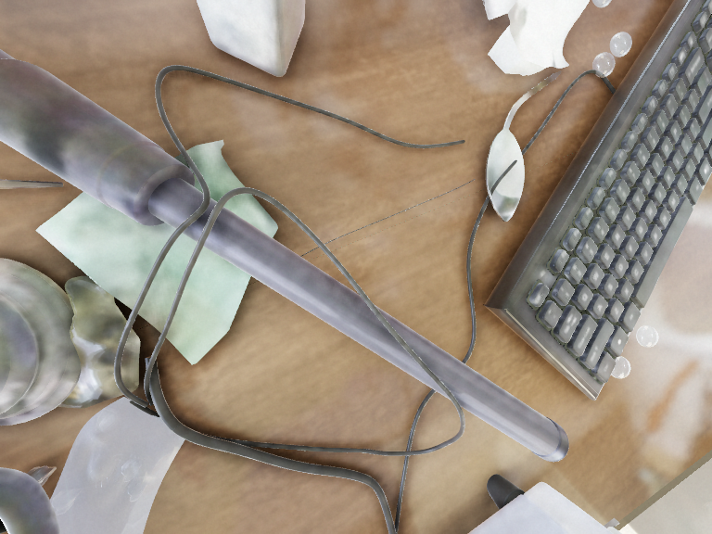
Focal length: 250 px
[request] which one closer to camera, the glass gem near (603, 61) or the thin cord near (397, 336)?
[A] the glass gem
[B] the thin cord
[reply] B
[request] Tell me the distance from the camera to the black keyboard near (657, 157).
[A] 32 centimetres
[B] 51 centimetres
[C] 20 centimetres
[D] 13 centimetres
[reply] C
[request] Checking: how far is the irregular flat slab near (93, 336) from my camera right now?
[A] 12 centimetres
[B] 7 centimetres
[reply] A
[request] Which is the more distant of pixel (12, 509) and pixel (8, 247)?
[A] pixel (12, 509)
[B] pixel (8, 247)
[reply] B
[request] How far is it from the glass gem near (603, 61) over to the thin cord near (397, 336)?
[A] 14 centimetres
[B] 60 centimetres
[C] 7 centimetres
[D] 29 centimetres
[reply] D
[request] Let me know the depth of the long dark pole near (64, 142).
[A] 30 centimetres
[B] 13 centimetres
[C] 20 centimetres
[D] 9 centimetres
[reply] D
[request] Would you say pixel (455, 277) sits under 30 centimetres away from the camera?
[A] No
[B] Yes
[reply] B
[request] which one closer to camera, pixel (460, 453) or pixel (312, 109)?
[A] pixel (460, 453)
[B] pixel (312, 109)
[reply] B
